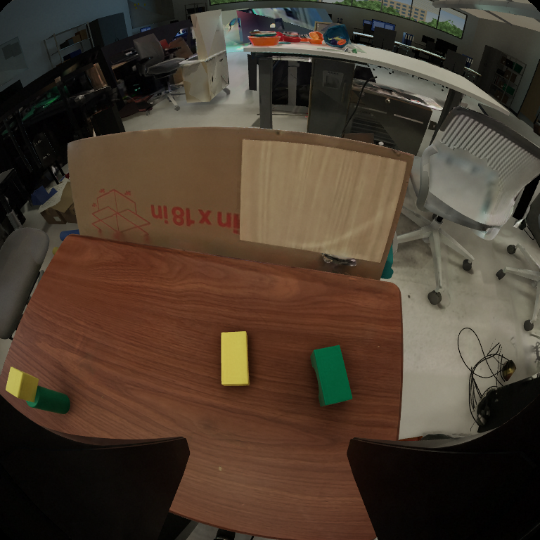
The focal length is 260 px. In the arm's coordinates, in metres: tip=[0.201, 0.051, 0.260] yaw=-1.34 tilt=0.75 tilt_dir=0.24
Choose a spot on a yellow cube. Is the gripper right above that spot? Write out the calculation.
Yellow cube: pixel (28, 382)
Where the gripper would land: (270, 431)
Gap right in the picture: about -0.266 m
Gap up in the picture: about 0.006 m
Picture right, in the arm's axes = (cos(yaw), sin(yaw)) = (cos(-1.34), sin(-1.34)) = (0.229, -0.973)
Picture up, in the arm's axes = (-sin(yaw), cos(yaw)) = (0.973, 0.229)
Move = gap right * picture right + gap up * picture up = -0.266 * (0.229, -0.973) + 0.006 * (0.973, 0.229) = (-0.055, 0.260) m
Target = tip + move = (0.201, 0.051) + (-0.055, 0.260) = (0.146, 0.311) m
Length of the move = sqrt((-0.055)^2 + 0.260^2) = 0.266 m
Lined up (within 0.02 m)? 0.266 >= 0.02, so no
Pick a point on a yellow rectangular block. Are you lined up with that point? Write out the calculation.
Yellow rectangular block: pixel (235, 367)
Where the gripper would land: (270, 431)
Gap right in the picture: about -0.037 m
Gap up in the picture: about 0.069 m
Picture right, in the arm's axes = (cos(yaw), sin(yaw)) = (cos(-1.34), sin(-1.34)) = (0.229, -0.973)
Picture up, in the arm's axes = (-sin(yaw), cos(yaw)) = (0.973, 0.229)
Move = gap right * picture right + gap up * picture up = -0.037 * (0.229, -0.973) + 0.069 * (0.973, 0.229) = (0.059, 0.052) m
Target = tip + move = (0.201, 0.051) + (0.059, 0.052) = (0.260, 0.103) m
Length of the move = sqrt(0.059^2 + 0.052^2) = 0.079 m
Lined up (within 0.02 m)? 0.079 >= 0.02, so no
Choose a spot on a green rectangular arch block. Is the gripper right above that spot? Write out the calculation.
Green rectangular arch block: pixel (330, 383)
Where the gripper would land: (270, 431)
Gap right in the picture: about 0.060 m
Gap up in the picture: about 0.049 m
Picture right, in the arm's axes = (cos(yaw), sin(yaw)) = (cos(-1.34), sin(-1.34)) = (0.229, -0.973)
Picture up, in the arm's axes = (-sin(yaw), cos(yaw)) = (0.973, 0.229)
Move = gap right * picture right + gap up * picture up = 0.060 * (0.229, -0.973) + 0.049 * (0.973, 0.229) = (0.061, -0.047) m
Target = tip + move = (0.201, 0.051) + (0.061, -0.047) = (0.262, 0.004) m
Length of the move = sqrt(0.061^2 + (-0.047)^2) = 0.077 m
Lined up (within 0.02 m)? 0.077 >= 0.02, so no
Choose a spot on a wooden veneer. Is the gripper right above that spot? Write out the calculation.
Wooden veneer: pixel (360, 220)
Where the gripper would land: (270, 431)
Gap right in the picture: about 0.123 m
Gap up in the picture: about 0.254 m
Picture right, in the arm's axes = (cos(yaw), sin(yaw)) = (cos(-1.34), sin(-1.34)) = (0.229, -0.973)
Picture up, in the arm's axes = (-sin(yaw), cos(yaw)) = (0.973, 0.229)
Move = gap right * picture right + gap up * picture up = 0.123 * (0.229, -0.973) + 0.254 * (0.973, 0.229) = (0.275, -0.062) m
Target = tip + move = (0.201, 0.051) + (0.275, -0.062) = (0.476, -0.011) m
Length of the move = sqrt(0.275^2 + (-0.062)^2) = 0.282 m
Lined up (within 0.02 m)? 0.282 >= 0.02, so no
